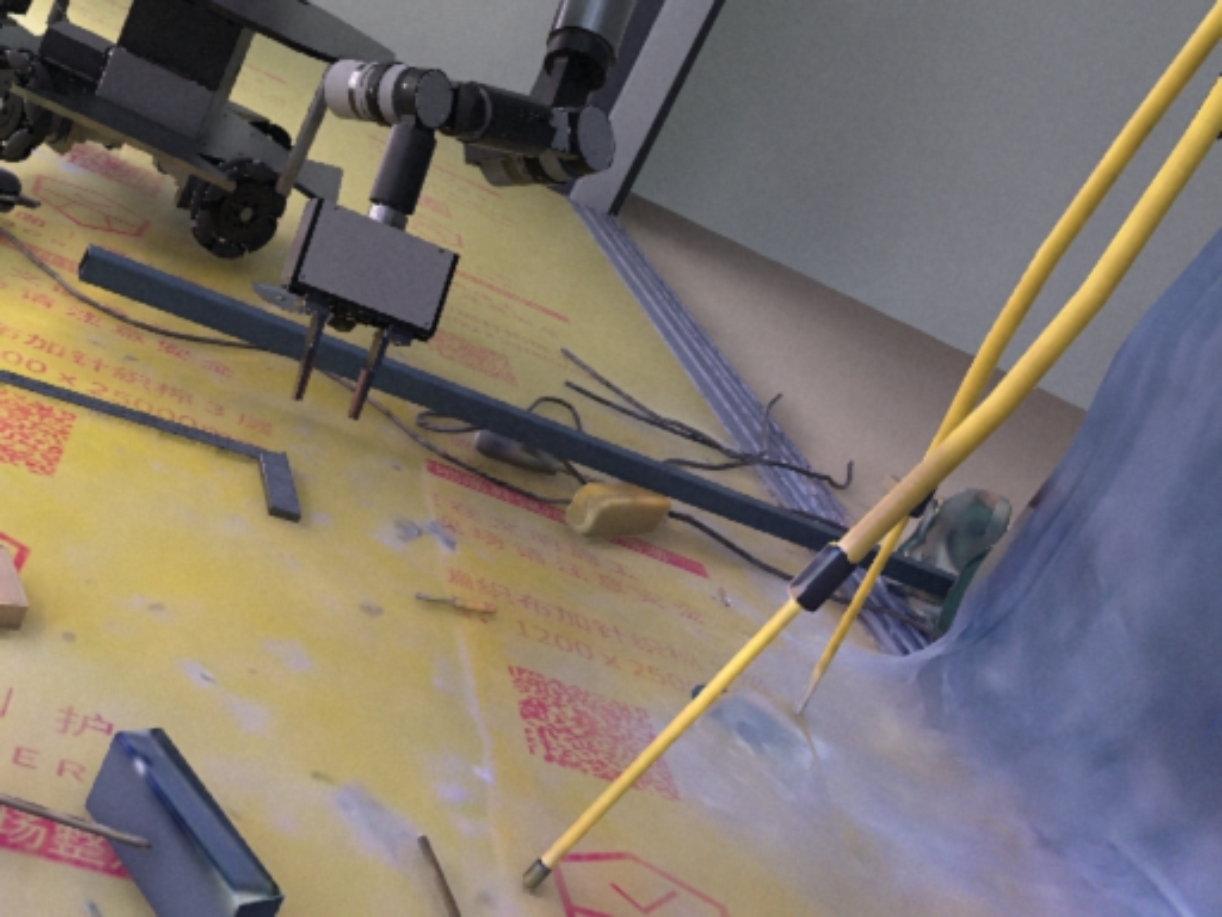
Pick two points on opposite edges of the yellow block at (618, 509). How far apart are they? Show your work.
Physical size ≈ 6.5 cm
Endpoints: (618, 482), (618, 537)
Size in the image = 537 − 482 = 55 px
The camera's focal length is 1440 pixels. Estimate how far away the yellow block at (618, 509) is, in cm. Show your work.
Distance from the camera = focal length × physical size ÷ size in the image = 1440 × 6.5 ÷ 55 = 170.2 cm
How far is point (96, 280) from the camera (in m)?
1.371
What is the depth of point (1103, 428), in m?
1.629
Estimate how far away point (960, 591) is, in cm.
190.0
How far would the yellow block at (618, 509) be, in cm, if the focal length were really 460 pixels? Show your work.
Distance from the camera = focal length × physical size ÷ size in the image = 460 × 6.5 ÷ 55 = 54.4 cm
